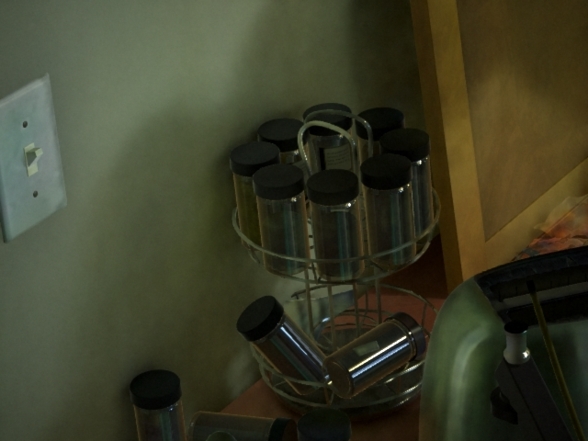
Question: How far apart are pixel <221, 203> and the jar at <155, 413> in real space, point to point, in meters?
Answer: 0.20 m

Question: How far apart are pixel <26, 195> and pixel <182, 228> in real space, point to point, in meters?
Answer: 0.22 m

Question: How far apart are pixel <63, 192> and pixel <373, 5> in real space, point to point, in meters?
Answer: 0.44 m

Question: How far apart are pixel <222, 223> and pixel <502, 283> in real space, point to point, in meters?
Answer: 0.27 m

